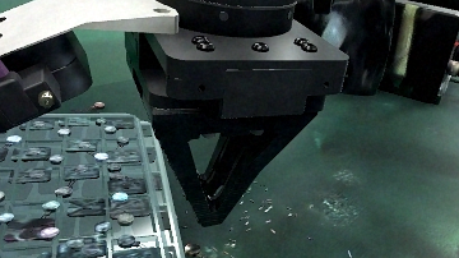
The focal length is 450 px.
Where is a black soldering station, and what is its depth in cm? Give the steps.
Pixel: (423, 73)
Edges: (435, 104), (454, 10)
Span in pixels = √((454 − 435)² + (104 − 10)²) = 96 px
Physical span ≈ 9.9 cm
Depth = focal length × physical span / span in pixels = 450 × 9.9 / 96 = 46.4 cm
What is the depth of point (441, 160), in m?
0.367
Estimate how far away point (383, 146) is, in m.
0.375
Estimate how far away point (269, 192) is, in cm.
28.7
